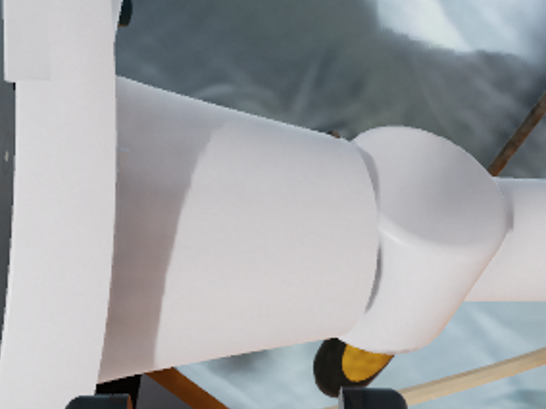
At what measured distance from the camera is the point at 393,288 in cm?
35.3

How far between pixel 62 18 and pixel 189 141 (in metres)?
0.053

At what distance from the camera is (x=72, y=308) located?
274 mm

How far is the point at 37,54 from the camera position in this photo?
0.915 ft

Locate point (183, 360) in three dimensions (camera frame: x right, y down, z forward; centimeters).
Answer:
(-2.2, 3.8, 32.8)

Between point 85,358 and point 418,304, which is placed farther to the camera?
point 418,304

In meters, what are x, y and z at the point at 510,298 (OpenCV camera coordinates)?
(0.068, 0.027, 0.382)

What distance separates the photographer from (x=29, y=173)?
0.893 ft

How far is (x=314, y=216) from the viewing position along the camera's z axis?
333 mm

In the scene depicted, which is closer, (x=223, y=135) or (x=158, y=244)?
(x=158, y=244)

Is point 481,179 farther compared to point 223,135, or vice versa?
point 481,179

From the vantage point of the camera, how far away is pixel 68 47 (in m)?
0.282

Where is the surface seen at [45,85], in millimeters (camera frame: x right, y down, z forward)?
(-48, -25, 278)

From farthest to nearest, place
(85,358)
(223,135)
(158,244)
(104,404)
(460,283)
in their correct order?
(460,283) → (223,135) → (158,244) → (85,358) → (104,404)

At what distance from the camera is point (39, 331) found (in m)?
0.272

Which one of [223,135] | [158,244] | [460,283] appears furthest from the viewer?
[460,283]

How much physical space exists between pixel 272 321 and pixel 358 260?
0.028 m

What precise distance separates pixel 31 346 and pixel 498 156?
0.957 feet

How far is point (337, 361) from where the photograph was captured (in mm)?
585

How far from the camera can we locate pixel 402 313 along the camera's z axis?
359mm

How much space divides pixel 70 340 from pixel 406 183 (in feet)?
0.387
